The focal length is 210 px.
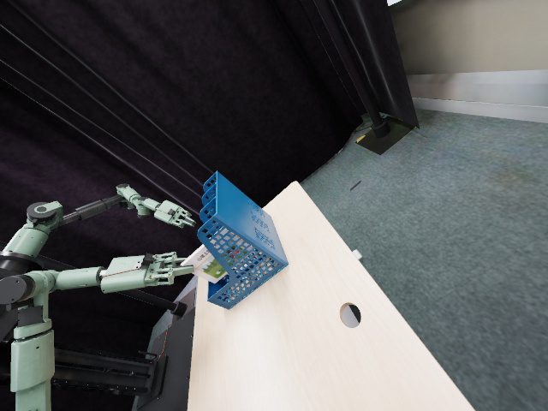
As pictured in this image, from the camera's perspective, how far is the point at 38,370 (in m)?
0.442

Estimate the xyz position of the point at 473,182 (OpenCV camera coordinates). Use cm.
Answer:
(98.2, -11.1, 102.2)

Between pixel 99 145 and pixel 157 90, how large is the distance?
0.850 meters

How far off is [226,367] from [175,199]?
1.985m

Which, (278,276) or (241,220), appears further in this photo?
(278,276)

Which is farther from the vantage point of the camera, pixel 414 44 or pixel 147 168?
pixel 147 168

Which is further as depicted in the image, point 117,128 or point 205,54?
point 117,128

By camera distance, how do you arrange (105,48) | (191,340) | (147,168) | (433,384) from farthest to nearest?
1. (147,168)
2. (105,48)
3. (191,340)
4. (433,384)

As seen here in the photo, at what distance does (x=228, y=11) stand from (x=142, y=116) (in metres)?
0.898

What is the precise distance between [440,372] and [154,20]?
1.809m

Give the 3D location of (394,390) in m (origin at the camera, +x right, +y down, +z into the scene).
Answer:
(0.190, 0.292, 0.328)

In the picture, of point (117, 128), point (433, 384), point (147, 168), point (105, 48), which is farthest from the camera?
point (147, 168)

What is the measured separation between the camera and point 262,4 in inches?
49.52

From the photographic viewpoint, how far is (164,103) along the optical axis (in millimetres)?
1438

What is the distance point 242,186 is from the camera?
73.62 inches

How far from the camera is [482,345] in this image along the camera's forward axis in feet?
2.336

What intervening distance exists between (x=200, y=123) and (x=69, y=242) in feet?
4.713

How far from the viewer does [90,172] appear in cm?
179.2

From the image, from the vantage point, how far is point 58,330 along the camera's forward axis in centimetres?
163.7

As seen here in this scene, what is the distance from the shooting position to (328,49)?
1470 millimetres

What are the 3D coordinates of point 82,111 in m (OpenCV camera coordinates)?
(-1.391, -0.681, 1.512)

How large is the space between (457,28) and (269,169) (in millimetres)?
1370

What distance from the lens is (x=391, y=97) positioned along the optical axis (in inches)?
52.39
